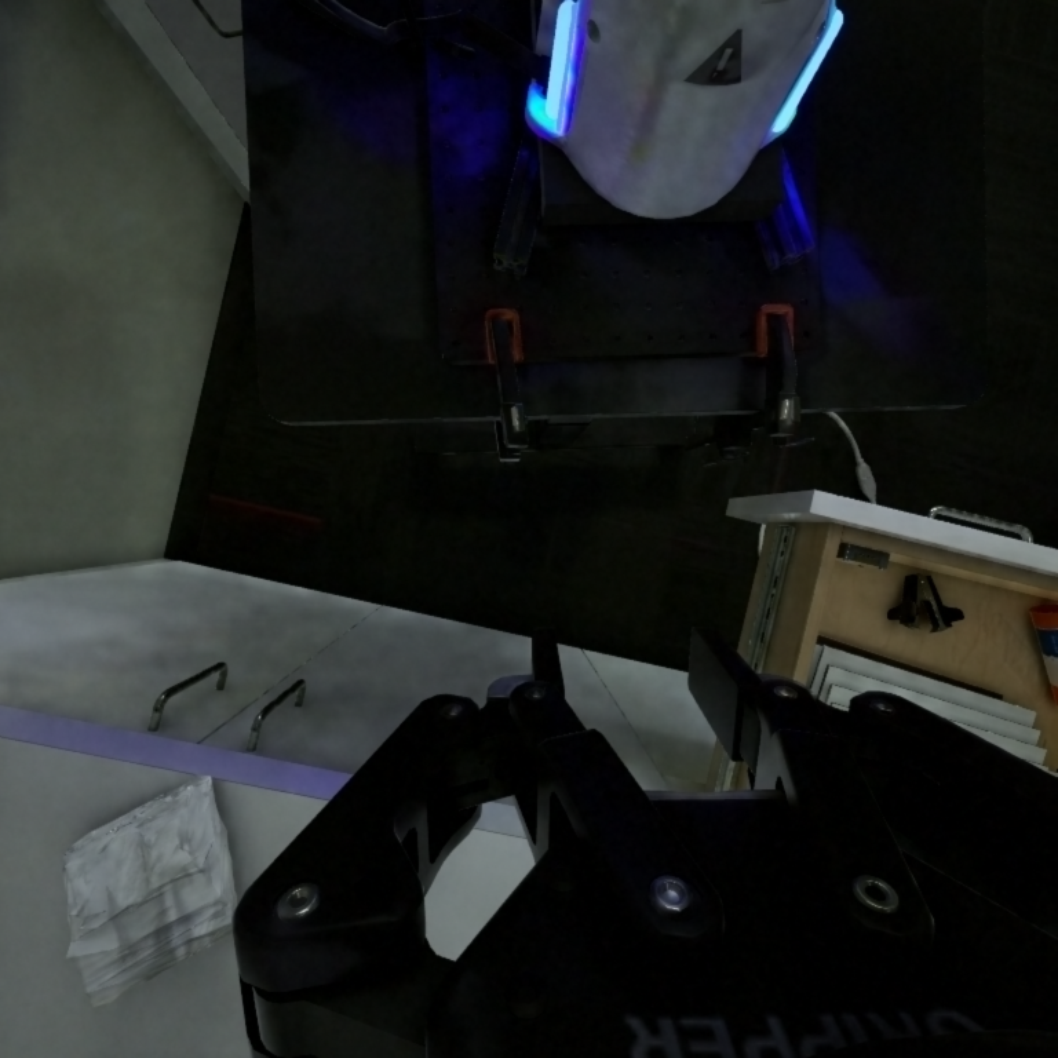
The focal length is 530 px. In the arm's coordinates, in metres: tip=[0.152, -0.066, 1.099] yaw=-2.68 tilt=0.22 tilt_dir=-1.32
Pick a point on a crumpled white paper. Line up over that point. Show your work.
Crumpled white paper: pixel (135, 901)
Spot straight below the gripper: (514, 537)
Offset right in the picture ≈ -0.241 m
Offset up in the picture ≈ -0.170 m
Picture right, in the arm's axes = (cos(yaw), sin(yaw)) = (cos(-2.68), sin(-2.68)) = (-0.895, -0.445)
Picture up, in the arm's axes = (-sin(yaw), cos(yaw)) = (0.445, -0.895)
Move = offset right · picture right + offset up · picture up = -0.241 · (-0.895, -0.445) + (-0.170) · (0.445, -0.895) = (0.140, 0.259) m
New position = tip + move = (0.152, -0.066) + (0.140, 0.259) = (0.292, 0.193) m
Distance to move = √(0.140² + 0.259²) = 0.294 m
Lined up before the move (within 0.02 m)? 0.294 ≥ 0.02, so no
